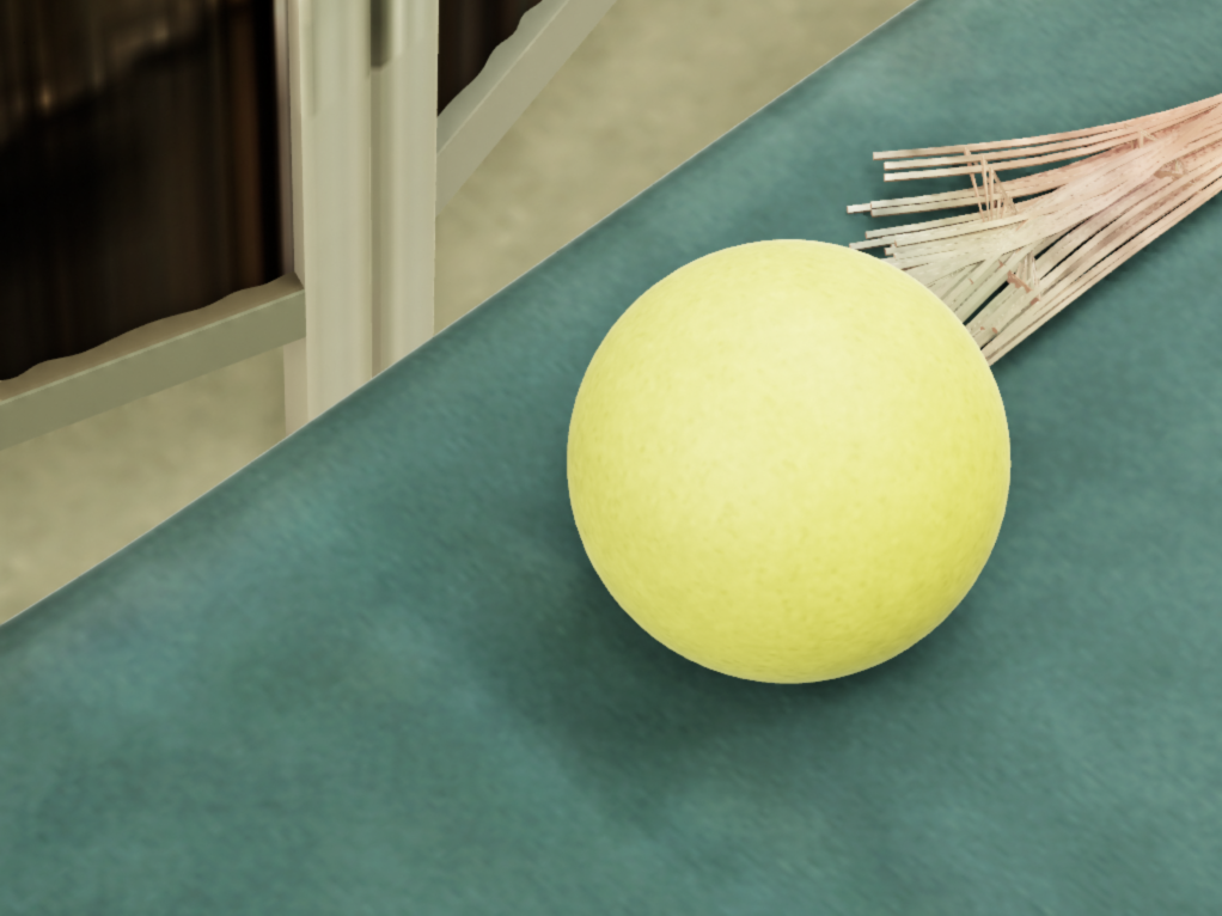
For a two-finger grasp, how wide is the yellow ball?
A: 0.088m B: 0.052m

B

What's the depth of the yellow ball in this frame?
A: 0.167m B: 0.574m C: 0.310m D: 1.064m

B

